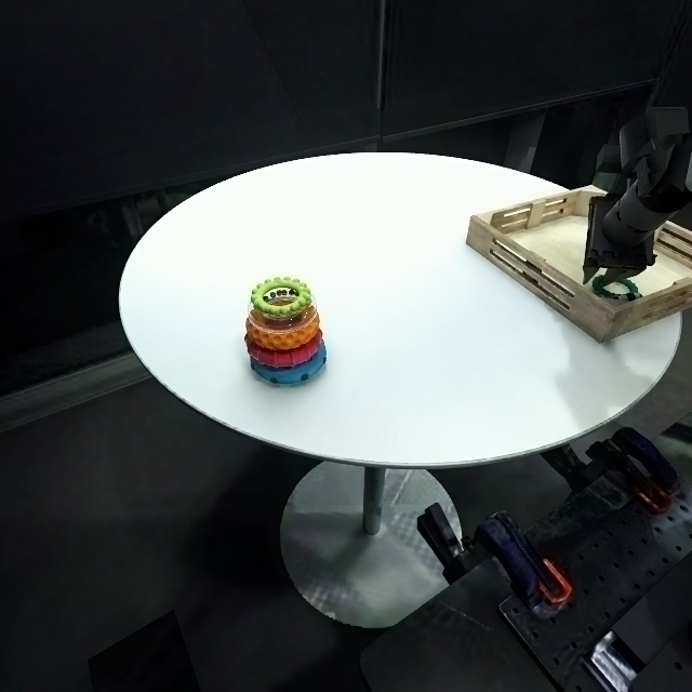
* **depth at the light green ring near (277,310):** 0.50 metres
* **range to the clear ring near (296,324):** 0.51 metres
* **depth at pixel (388,397):** 0.55 metres
* **pixel (406,176) to pixel (345,290) straight line:** 0.46 metres
* **the light green ring near (277,310) ↔ the clear ring near (296,324) distance:** 0.03 metres
